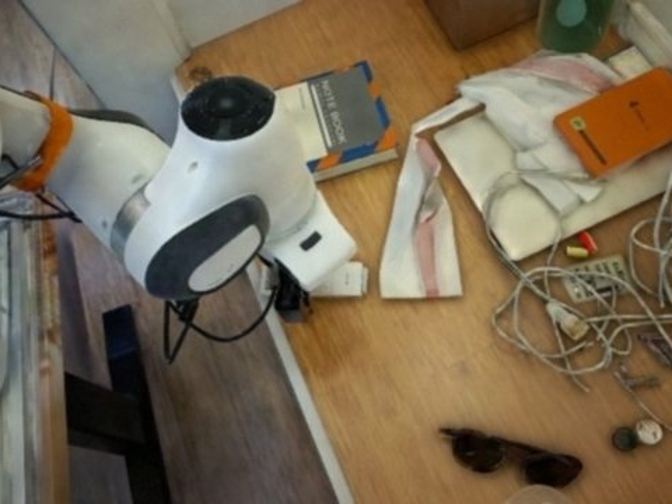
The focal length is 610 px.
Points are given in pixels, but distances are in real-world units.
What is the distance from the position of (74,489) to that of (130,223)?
1250mm

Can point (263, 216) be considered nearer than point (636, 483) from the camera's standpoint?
Yes

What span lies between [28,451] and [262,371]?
80.0 centimetres

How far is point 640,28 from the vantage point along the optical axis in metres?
0.823

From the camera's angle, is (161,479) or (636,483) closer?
(636,483)

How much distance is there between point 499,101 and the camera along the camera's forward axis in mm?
789

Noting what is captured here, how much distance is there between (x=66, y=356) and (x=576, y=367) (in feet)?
4.388

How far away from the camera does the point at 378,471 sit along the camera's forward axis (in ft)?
2.237

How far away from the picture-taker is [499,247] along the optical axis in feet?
2.428

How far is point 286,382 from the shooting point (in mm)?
1491

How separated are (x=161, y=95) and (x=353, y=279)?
487 millimetres

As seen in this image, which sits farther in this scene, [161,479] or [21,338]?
[161,479]

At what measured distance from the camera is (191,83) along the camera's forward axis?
3.100 ft

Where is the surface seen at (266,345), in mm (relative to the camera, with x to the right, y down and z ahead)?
(-173, 233, 1537)

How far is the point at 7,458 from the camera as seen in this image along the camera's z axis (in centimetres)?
73.6

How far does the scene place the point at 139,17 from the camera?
0.864 meters

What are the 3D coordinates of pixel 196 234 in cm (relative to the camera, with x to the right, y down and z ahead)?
(-10.2, -1.3, 45.1)
